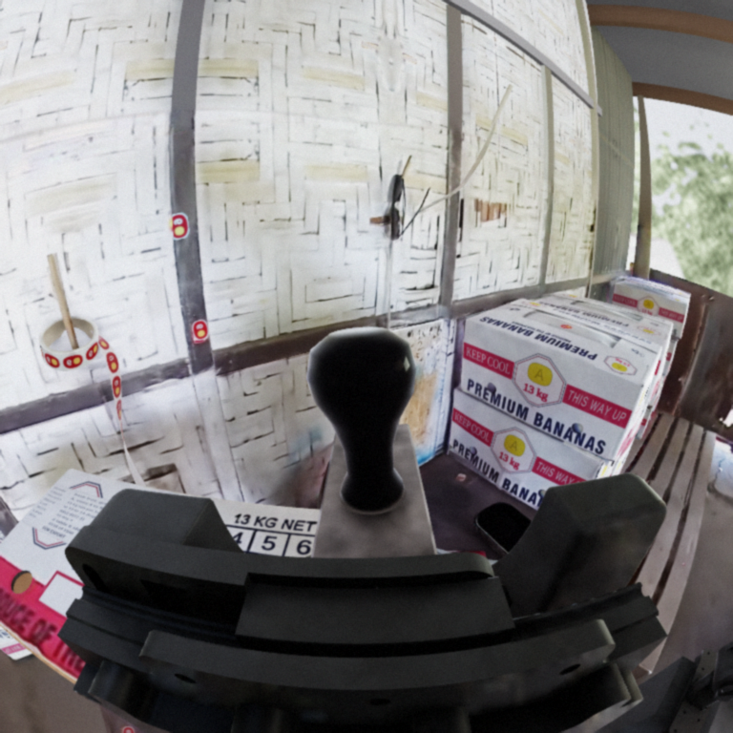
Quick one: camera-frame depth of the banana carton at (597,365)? 69 centimeters
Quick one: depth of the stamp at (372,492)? 12 centimeters
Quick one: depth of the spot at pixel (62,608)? 16 centimeters
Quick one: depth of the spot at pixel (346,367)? 10 centimeters
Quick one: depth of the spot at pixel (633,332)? 89 centimeters
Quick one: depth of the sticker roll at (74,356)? 39 centimeters
